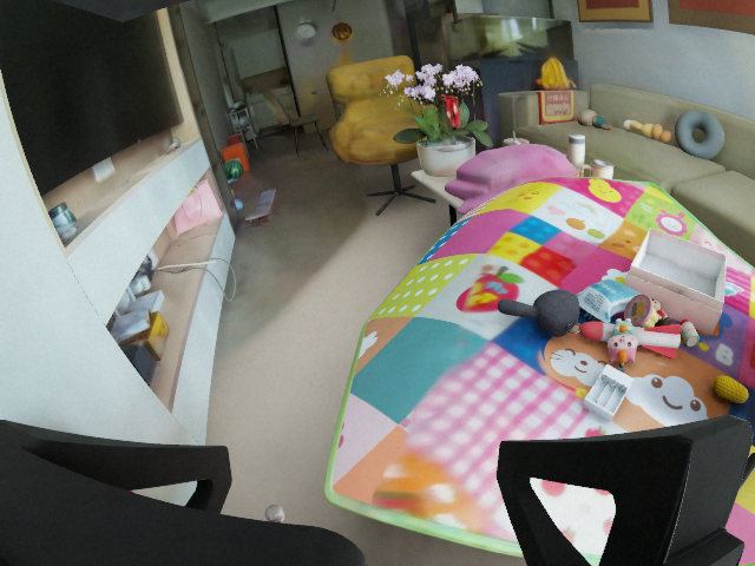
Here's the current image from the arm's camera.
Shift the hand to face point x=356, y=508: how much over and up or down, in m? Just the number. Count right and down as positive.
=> [-0.02, 0.22]
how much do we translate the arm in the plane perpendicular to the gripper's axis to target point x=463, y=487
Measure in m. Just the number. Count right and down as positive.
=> [0.10, 0.17]
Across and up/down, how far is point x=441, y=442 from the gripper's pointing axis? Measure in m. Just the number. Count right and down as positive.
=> [0.09, 0.13]
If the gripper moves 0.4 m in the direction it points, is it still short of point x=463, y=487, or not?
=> no
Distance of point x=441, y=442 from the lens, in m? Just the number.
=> 0.42
